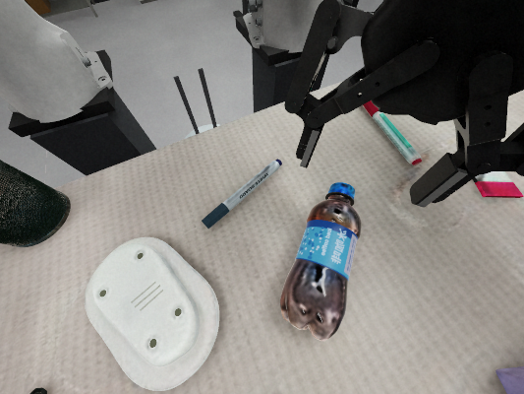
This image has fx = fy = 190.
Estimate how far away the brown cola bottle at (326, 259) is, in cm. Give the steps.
Real span ≈ 14.2 cm
Edges: (304, 329), (348, 195)
Span in pixels = √((348 - 304)² + (329 - 195)²) = 141 px
Depth = focal length · real span / span in pixels = 190 · 14.2 / 141 = 19.1 cm
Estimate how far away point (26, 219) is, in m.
0.215
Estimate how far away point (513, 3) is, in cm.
7.2
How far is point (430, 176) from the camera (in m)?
0.138
